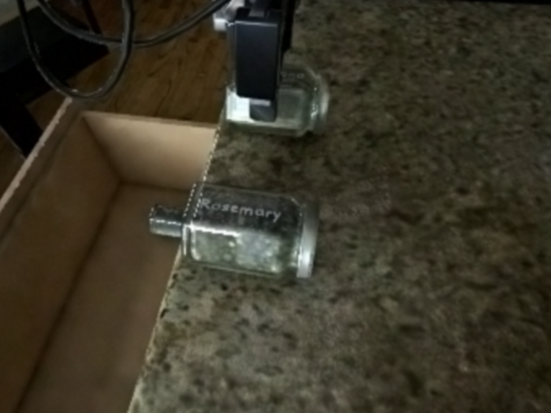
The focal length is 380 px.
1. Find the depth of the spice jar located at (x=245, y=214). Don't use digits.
two hundred fifty-one millimetres
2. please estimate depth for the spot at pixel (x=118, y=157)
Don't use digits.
seven hundred seventy-nine millimetres
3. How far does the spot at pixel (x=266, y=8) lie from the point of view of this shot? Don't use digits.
two hundred sixteen millimetres
